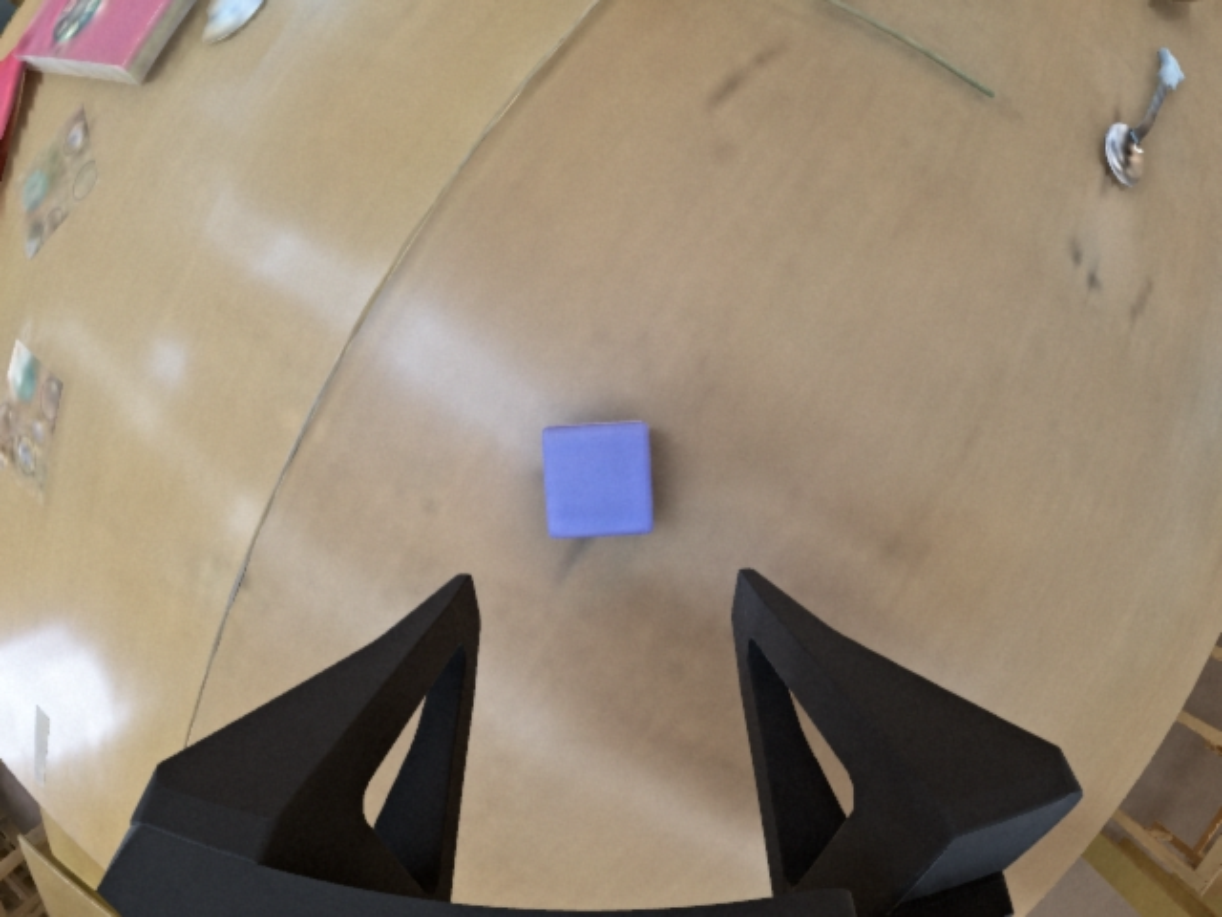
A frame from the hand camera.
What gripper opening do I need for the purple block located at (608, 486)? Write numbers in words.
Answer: Twenty-eight millimetres.
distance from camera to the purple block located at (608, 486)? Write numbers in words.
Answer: One hundred fifty-one millimetres.
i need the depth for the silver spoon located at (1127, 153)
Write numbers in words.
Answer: One hundred sixty-five millimetres.
